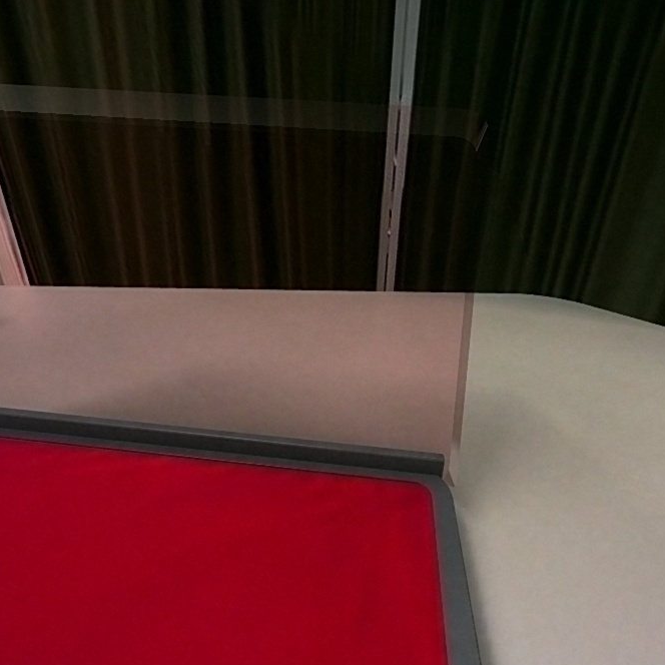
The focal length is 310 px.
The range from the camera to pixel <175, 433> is 3.0 inches.
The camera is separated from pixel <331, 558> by 1.9 inches.
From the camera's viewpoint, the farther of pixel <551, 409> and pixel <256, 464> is pixel <551, 409>.
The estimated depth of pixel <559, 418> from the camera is 3.8 inches.
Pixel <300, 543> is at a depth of 2.1 inches.
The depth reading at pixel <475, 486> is 2.8 inches.
